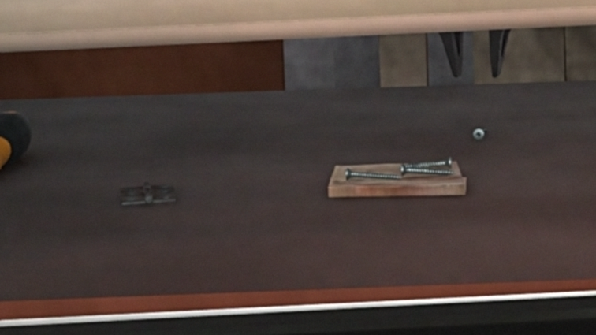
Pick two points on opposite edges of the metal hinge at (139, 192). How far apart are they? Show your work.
Actual size ~ 3.3 cm
Opposite edges: (120, 194), (174, 190)
Size in pixels = sqrt((174 - 120)**2 + (194 - 190)**2) = 54 px
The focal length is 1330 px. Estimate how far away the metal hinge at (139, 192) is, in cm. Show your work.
Distance from the camera = focal length * actual size / size in pixels = 1330 * 3.3 / 54 = 81.3 cm
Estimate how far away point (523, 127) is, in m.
1.04
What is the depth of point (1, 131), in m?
0.92
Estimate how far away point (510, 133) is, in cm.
101.3
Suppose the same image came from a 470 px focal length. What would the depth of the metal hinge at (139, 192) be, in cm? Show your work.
Distance from the camera = focal length * actual size / size in pixels = 470 * 3.3 / 54 = 28.7 cm
